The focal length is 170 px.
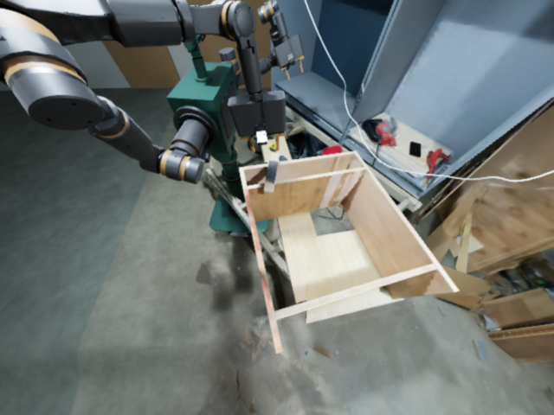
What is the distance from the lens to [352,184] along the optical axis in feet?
2.642

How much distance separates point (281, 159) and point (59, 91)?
94.0 centimetres

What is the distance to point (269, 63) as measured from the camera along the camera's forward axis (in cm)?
107.1

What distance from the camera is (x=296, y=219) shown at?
90.3 cm

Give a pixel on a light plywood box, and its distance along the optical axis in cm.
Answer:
[413,273], 50.4 cm

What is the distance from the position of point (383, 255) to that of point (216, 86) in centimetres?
96.0

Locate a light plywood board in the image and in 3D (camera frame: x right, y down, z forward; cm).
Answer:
[293,231], at (8.6, 12.2, 86.6)

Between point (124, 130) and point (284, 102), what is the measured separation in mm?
348

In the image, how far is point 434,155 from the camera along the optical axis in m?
1.090

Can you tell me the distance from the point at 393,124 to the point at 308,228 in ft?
3.384

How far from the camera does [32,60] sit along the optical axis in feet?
0.603

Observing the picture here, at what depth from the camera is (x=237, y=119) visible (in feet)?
1.461

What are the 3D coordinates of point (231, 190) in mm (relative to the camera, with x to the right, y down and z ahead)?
(-330, -123, 1232)

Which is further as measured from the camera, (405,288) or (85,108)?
(405,288)

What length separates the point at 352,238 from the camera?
2.816 ft

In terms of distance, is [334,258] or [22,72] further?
[334,258]

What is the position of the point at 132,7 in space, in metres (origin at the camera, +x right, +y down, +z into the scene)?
(-0.202, -0.280, 0.237)

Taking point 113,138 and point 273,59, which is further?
point 273,59

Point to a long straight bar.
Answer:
(225, 194)

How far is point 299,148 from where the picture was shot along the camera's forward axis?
157.6cm

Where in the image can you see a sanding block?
(273, 162)
